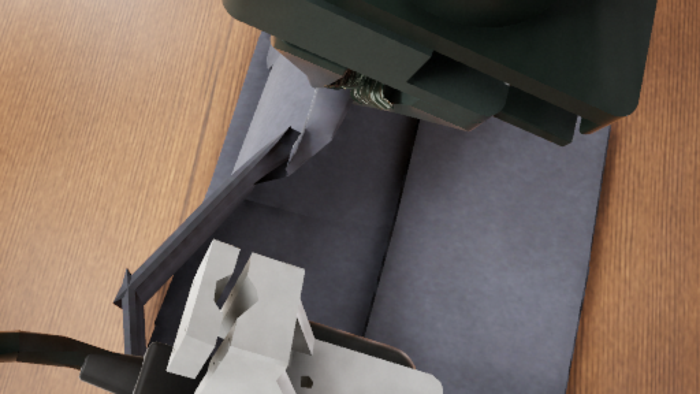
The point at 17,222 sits three hundred twenty-one millimetres from the camera.
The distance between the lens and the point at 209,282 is one hundred eighteen millimetres.
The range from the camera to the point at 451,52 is one hundred forty-eight millimetres.
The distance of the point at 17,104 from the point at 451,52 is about two hundred sixty-four millimetres.
